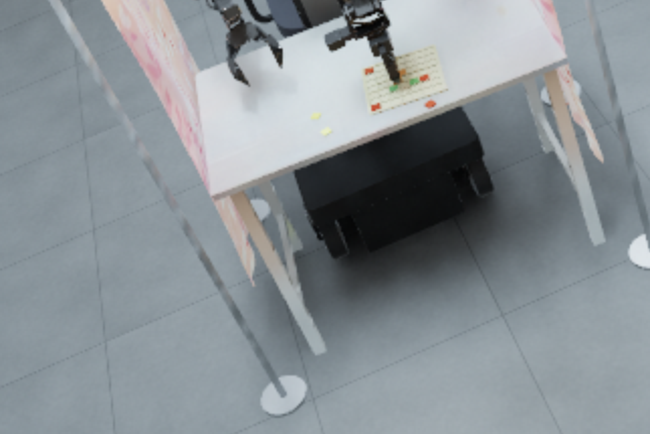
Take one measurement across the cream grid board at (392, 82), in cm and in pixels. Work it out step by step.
Actual span ≈ 21.8 cm
Opposite edges: (365, 92), (441, 67)
Span in pixels = √((441 - 365)² + (92 - 67)²) = 80 px
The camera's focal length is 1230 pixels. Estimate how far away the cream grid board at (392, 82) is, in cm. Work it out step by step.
Depth = focal length × actual span / span in pixels = 1230 × 21.8 / 80 = 335.2 cm
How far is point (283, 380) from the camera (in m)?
3.631
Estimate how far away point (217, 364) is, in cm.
377.9
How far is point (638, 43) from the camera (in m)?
4.380
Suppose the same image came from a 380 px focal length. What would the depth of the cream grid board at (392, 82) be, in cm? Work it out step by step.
Depth = focal length × actual span / span in pixels = 380 × 21.8 / 80 = 103.5 cm
